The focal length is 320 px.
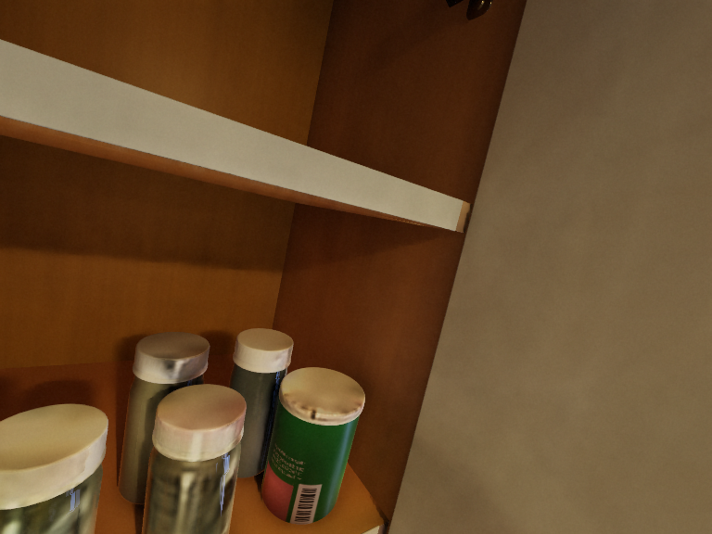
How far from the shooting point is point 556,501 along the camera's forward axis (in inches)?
5.85

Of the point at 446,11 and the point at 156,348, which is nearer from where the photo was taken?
the point at 156,348

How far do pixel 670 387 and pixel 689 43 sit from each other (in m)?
0.14

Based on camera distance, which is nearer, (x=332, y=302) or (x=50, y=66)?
(x=50, y=66)

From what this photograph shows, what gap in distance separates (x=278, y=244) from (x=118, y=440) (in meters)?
0.26

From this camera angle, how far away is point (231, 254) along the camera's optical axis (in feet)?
1.31

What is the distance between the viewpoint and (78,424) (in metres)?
0.15

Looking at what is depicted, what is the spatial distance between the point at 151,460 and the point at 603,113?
281mm

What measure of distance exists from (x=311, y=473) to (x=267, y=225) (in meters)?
0.29

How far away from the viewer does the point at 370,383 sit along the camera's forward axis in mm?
267

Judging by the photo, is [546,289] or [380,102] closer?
[546,289]

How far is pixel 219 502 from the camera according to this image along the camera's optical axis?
0.17 m

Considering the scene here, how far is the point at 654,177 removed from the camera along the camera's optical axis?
0.433ft

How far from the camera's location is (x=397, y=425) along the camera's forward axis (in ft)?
0.78

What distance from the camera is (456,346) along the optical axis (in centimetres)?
19.7

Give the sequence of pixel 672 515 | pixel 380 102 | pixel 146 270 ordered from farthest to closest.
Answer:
pixel 146 270
pixel 380 102
pixel 672 515

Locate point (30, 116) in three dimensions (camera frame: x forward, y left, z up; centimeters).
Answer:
(8.9, 9.1, 4.2)

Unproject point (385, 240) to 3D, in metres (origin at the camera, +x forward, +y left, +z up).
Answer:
(0.269, -0.025, 0.022)

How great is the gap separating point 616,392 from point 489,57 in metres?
0.20

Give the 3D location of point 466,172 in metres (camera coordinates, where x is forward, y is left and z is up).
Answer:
(0.208, -0.073, 0.062)

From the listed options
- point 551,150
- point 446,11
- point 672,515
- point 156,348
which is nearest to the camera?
point 672,515

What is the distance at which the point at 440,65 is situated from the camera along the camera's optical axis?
23.6cm

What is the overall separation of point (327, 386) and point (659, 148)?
22.7 cm
